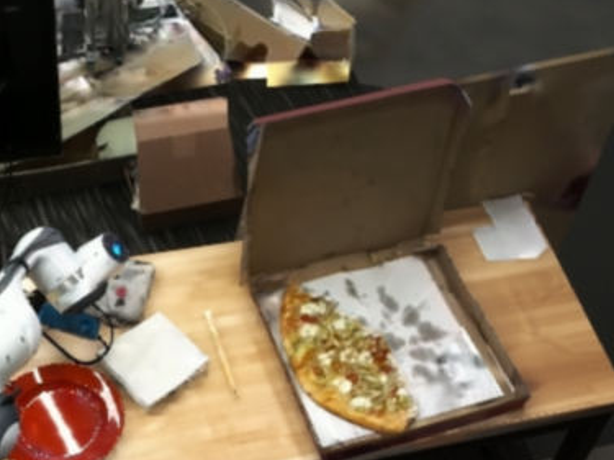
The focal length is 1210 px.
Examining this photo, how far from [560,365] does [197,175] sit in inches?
63.69

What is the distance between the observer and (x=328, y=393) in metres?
2.549

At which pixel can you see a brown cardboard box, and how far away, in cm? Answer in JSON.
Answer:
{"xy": [208, 187], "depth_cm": 394.1}

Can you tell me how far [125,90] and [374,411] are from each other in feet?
6.426

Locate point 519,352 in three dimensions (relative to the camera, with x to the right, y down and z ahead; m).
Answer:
(0.473, 0.273, 2.695)

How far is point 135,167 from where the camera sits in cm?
403.5

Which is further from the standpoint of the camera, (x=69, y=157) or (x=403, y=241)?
(x=69, y=157)

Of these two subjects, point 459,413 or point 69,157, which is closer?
point 459,413

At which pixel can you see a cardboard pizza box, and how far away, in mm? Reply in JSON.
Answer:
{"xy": [346, 154], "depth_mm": 2606}

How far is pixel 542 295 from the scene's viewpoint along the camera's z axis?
110.54 inches

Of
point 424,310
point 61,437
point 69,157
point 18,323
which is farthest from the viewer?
point 69,157

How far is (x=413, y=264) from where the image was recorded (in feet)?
9.232

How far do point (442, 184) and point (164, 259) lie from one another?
0.651 meters

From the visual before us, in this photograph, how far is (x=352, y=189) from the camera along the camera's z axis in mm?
2674

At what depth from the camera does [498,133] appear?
2.806 m

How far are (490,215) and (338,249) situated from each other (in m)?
0.423

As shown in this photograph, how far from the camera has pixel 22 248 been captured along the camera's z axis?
2.275 m

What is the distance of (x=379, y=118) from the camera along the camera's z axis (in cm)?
258.1

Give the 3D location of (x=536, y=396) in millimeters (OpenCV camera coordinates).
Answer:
(496, 361, 2624)
